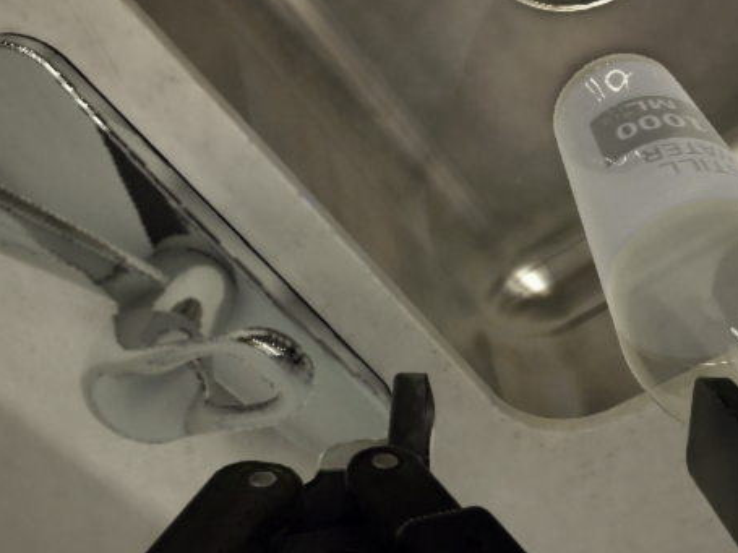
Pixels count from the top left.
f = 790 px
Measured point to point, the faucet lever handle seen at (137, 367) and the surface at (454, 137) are 29 cm apart.
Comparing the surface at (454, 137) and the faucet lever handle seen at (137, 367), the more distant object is the surface at (454, 137).
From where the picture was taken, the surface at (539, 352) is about 48 cm away.
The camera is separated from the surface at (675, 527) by 43 cm.
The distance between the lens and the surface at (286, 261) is 36 cm.
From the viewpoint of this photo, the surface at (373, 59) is 46 cm away.
